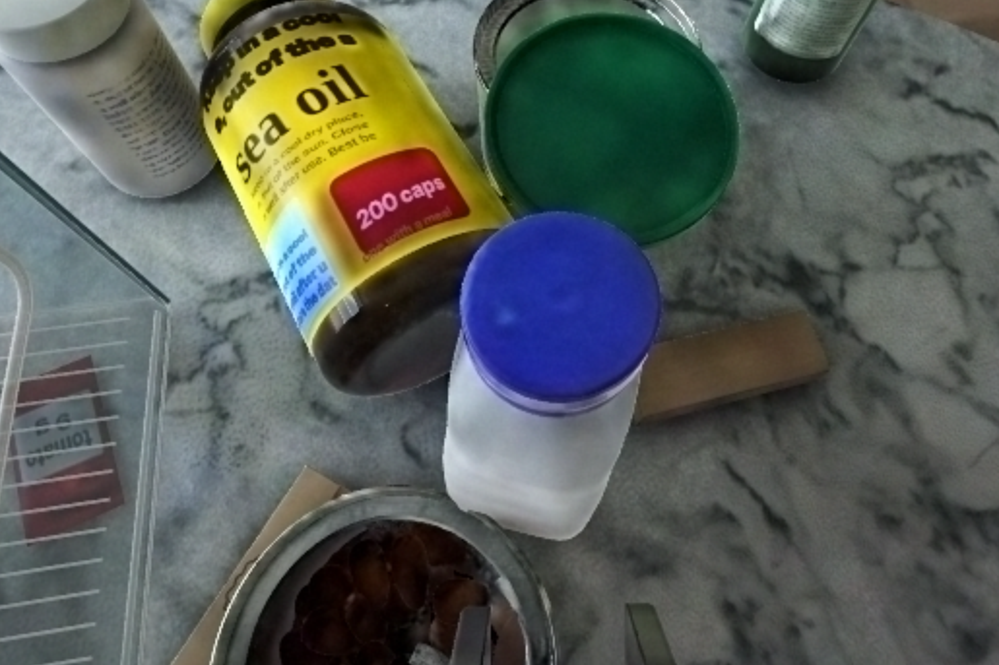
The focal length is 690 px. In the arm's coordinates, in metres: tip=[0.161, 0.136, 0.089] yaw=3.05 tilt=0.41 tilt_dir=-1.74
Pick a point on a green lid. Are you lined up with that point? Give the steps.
Green lid: at (637, 159)
Going straight down, the gripper lands at: (555, 645)
Offset right in the picture ≈ 0.030 m
Offset up in the picture ≈ 0.142 m
Picture right, in the arm's axes = (cos(yaw), sin(yaw)) = (cos(3.05), sin(3.05)) = (-0.996, 0.091)
Picture up, in the arm's axes = (-sin(yaw), cos(yaw)) = (-0.091, -0.996)
Move = offset right × picture right + offset up × picture up = 0.030 × (-0.996, 0.091) + 0.142 × (-0.091, -0.996) = (-0.043, -0.139) m
New position = tip + move = (0.161, 0.136) + (-0.043, -0.139) = (0.118, -0.003) m
Distance to move = √((-0.043)² + (-0.139)²) = 0.145 m
Lined up (within 0.02 m)? 0.145 ≥ 0.02, so no
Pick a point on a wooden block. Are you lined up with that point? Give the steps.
Wooden block: at (753, 344)
Going straight down, the gripper lands at: (555, 645)
Offset right in the picture ≈ 0.079 m
Offset up in the picture ≈ 0.097 m
Picture right, in the arm's axes = (cos(yaw), sin(yaw)) = (cos(3.05), sin(3.05)) = (-0.996, 0.091)
Picture up, in the arm's axes = (-sin(yaw), cos(yaw)) = (-0.091, -0.996)
Move = offset right × picture right + offset up × picture up = 0.079 × (-0.996, 0.091) + 0.097 × (-0.091, -0.996) = (-0.088, -0.089) m
New position = tip + move = (0.161, 0.136) + (-0.088, -0.089) = (0.073, 0.047) m
Distance to move = √((-0.088)² + (-0.089)²) = 0.125 m
Lined up (within 0.02 m)? 0.125 ≥ 0.02, so no
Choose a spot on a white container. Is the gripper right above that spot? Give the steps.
White container: at (144, 115)
Going straight down, the gripper lands at: (555, 645)
Offset right in the picture ≈ -0.147 m
Offset up in the picture ≈ 0.171 m
Picture right, in the arm's axes = (cos(yaw), sin(yaw)) = (cos(3.05), sin(3.05)) = (-0.996, 0.091)
Picture up, in the arm's axes = (-sin(yaw), cos(yaw)) = (-0.091, -0.996)
Move = offset right × picture right + offset up × picture up = -0.147 × (-0.996, 0.091) + 0.171 × (-0.091, -0.996) = (0.131, -0.184) m
New position = tip + move = (0.161, 0.136) + (0.131, -0.184) = (0.292, -0.048) m
Distance to move = √(0.131² + (-0.184)²) = 0.226 m
Lined up (within 0.02 m)? 0.226 ≥ 0.02, so no
